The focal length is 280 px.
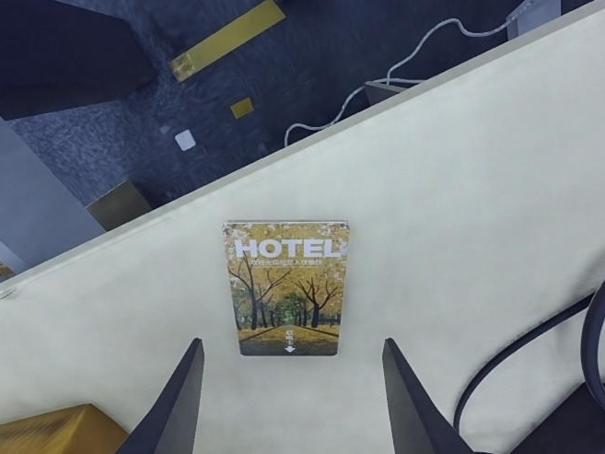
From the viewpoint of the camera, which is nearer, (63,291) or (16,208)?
(63,291)

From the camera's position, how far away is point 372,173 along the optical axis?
4.22 inches

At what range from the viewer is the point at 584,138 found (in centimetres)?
10.3

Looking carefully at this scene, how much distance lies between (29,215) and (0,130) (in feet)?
0.193

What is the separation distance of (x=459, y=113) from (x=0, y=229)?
23.5 centimetres

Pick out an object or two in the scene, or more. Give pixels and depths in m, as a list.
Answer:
- yellow card [286,292]: 0.134 m

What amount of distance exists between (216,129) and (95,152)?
15.38 inches

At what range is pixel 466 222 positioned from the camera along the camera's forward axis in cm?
12.0

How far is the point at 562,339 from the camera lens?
159 mm

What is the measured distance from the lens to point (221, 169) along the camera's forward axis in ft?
2.815

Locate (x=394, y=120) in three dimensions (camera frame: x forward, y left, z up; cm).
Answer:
(9.7, -3.2, 3.8)

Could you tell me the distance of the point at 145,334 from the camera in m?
0.150

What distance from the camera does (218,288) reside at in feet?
0.442

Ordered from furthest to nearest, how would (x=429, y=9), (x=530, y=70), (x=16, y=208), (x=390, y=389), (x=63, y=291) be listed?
(x=429, y=9) → (x=16, y=208) → (x=63, y=291) → (x=390, y=389) → (x=530, y=70)

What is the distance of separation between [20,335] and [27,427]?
8.3cm

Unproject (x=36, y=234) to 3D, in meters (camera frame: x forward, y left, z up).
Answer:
(0.167, 0.167, -0.004)

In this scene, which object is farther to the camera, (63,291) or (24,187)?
(24,187)

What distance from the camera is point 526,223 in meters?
0.121
